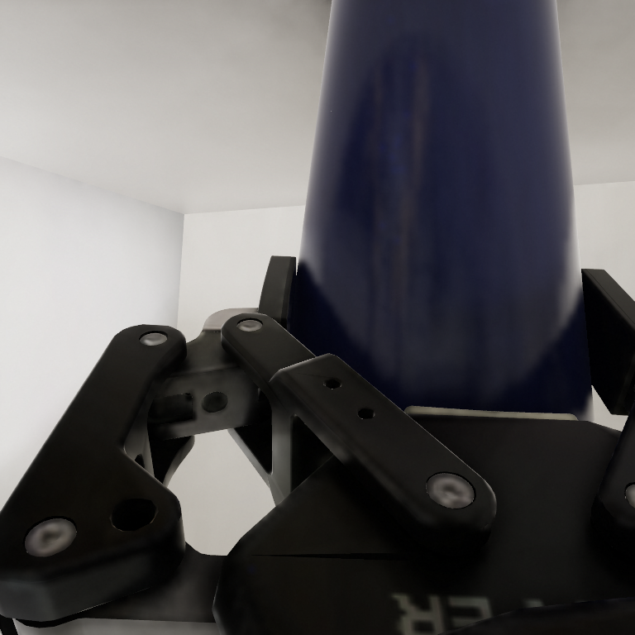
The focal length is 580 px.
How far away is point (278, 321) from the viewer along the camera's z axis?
0.124 m

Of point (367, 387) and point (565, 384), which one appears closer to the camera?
point (367, 387)

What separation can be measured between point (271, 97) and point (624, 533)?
0.729 ft

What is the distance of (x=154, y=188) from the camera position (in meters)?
0.421

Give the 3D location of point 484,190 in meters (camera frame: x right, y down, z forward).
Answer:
(0.036, -0.028, 0.126)

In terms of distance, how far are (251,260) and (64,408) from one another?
0.582 feet

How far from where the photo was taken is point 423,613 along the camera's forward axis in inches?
2.59

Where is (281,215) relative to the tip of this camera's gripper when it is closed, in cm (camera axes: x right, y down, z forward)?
(-6.1, -7.0, 28.6)

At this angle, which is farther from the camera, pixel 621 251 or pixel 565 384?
pixel 621 251

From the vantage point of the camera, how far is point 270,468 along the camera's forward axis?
0.113 meters

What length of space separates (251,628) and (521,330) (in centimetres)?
8.3

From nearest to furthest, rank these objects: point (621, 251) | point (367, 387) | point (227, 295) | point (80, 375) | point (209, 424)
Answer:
point (367, 387), point (209, 424), point (621, 251), point (80, 375), point (227, 295)

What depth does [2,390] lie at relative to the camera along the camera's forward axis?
364mm

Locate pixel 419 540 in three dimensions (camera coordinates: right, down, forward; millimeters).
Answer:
(13, 28, 72)

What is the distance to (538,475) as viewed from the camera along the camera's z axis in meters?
0.086

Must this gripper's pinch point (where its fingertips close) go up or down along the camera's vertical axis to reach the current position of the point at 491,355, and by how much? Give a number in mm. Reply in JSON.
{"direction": "down", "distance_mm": 19}

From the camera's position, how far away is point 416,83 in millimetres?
131

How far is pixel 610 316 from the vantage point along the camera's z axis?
0.136 meters

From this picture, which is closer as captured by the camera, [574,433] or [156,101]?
[574,433]

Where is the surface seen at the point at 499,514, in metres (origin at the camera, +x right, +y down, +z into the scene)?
(0.025, 0.027, 0.079)

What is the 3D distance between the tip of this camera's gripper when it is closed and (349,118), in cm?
5.4

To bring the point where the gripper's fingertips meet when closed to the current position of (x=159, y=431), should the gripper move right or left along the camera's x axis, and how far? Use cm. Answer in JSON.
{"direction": "left", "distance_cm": 6.4}

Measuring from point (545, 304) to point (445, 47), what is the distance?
0.062 metres

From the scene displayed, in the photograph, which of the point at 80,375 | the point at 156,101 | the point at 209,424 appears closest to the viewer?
the point at 209,424

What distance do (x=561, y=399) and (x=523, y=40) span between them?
0.272ft

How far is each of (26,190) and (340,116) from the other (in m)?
0.304

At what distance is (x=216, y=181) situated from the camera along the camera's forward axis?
391 millimetres
